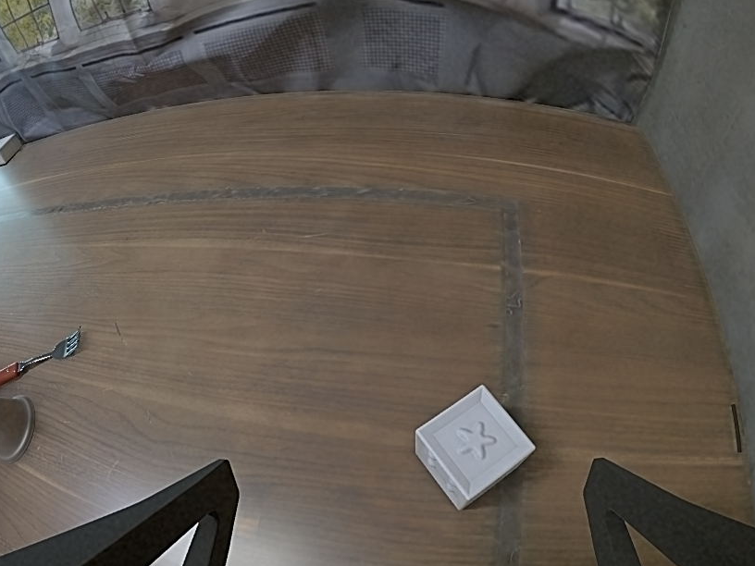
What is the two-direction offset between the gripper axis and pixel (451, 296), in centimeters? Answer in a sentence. Move the gripper 3.7cm right and 3.9cm down.
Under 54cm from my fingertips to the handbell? yep
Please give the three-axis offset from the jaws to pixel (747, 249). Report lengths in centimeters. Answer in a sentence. It needs 33.0cm right, 3.0cm up and 23.6cm forward.
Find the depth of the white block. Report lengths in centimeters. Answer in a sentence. That's 24.8cm.
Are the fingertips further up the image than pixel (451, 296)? Nope.
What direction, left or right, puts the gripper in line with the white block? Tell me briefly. Right for the white block.
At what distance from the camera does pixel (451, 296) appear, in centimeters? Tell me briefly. Depth: 36.3cm.
